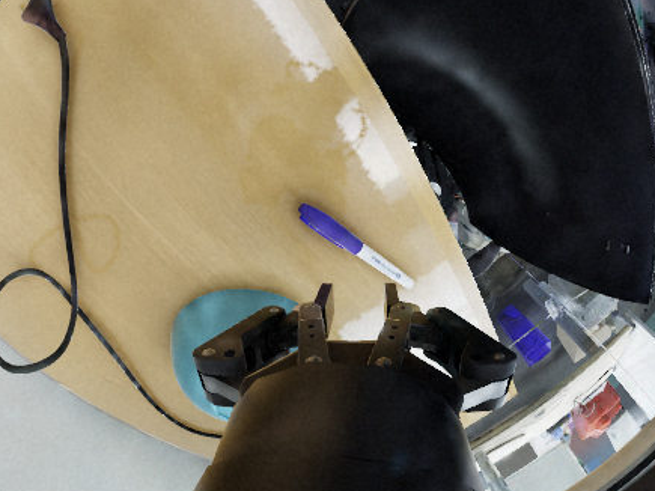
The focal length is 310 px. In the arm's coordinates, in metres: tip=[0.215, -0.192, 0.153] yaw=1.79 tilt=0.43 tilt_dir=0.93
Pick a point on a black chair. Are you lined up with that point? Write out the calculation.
Black chair: at (559, 115)
Spot straight below the gripper: (338, 246)
Error right in the picture ≈ 0.187 m
Error up in the picture ≈ 0.122 m
Picture right, in the arm's axes = (cos(yaw), sin(yaw)) = (cos(1.79), sin(1.79)) = (-0.217, 0.976)
Picture up, in the arm's axes = (-sin(yaw), cos(yaw)) = (-0.976, -0.217)
Move = error right × picture right + error up × picture up = 0.187 × (-0.217, 0.976) + 0.122 × (-0.976, -0.217) = (-0.160, 0.156) m
Target = tip + move = (0.215, -0.192) + (-0.160, 0.156) = (0.055, -0.036) m
Distance to move = √((-0.160)² + 0.156²) = 0.223 m
Lined up (within 0.02 m)? 0.223 ≥ 0.02, so no
